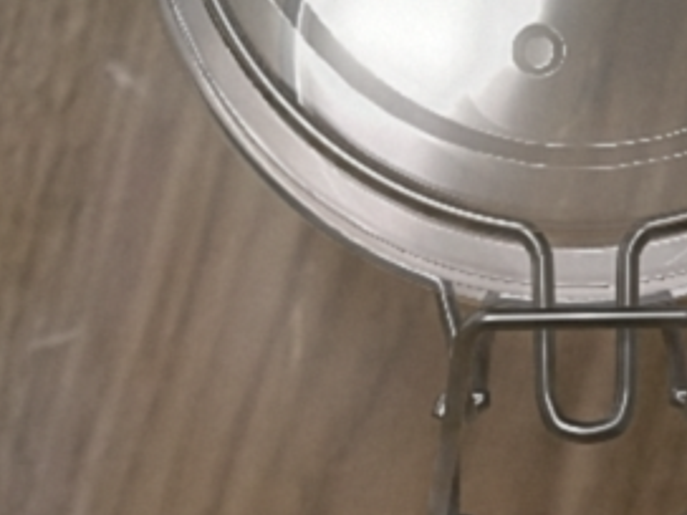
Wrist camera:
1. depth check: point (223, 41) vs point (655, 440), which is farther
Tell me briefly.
Farther: point (655, 440)
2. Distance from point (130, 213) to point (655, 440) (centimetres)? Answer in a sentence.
My estimate is 8.6cm.
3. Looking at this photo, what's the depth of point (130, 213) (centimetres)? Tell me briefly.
Maybe 20.1cm.
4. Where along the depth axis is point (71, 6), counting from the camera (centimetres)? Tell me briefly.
20.4cm, roughly.
